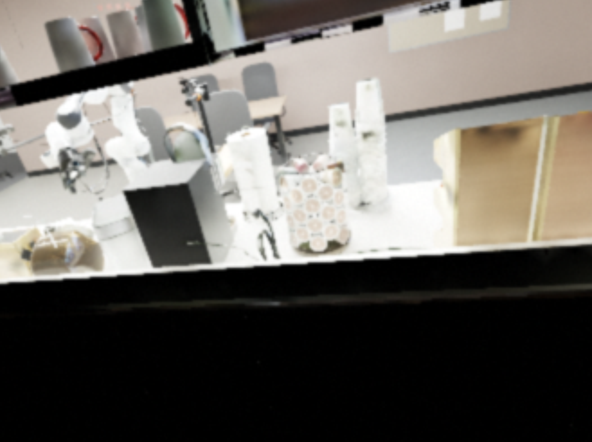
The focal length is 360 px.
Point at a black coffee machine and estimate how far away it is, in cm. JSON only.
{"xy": [191, 182], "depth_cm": 99.5}
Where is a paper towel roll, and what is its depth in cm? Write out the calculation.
Pixel: (254, 164)
Edges: (236, 173), (271, 167)
Span in pixels = sqrt((271 - 236)^2 + (173 - 167)^2) = 36 px
Actual span ≈ 12.9 cm
Depth = focal length * actual span / span in pixels = 360 * 12.9 / 36 = 129.0 cm
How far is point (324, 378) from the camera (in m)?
1.092
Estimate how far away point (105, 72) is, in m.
0.783
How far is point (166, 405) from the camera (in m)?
1.300
